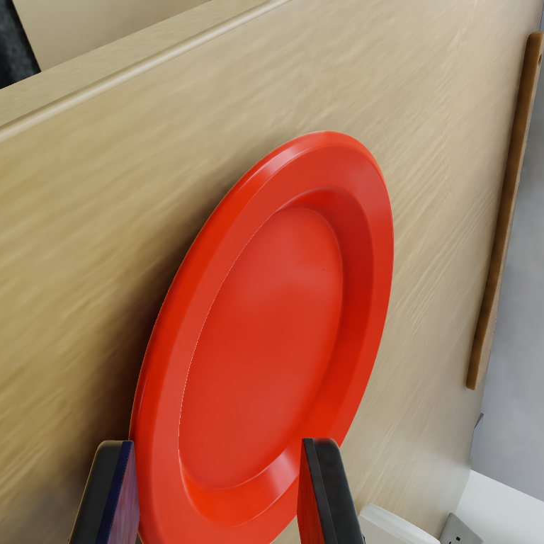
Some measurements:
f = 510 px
Looking through the gripper camera, what's the vertical distance between the gripper's aim line and the red plate at x=286, y=238?
Options: 1.3 inches up | 1.3 inches down
1.3 inches up
Robot, how far are your fingertips from the point at x=310, y=0?
Options: 2.8 inches | 15.2 inches | 8.6 inches | 4.9 inches
4.9 inches
does the tool need to go right to center on the red plate at x=286, y=238
Options: Yes | No
Yes
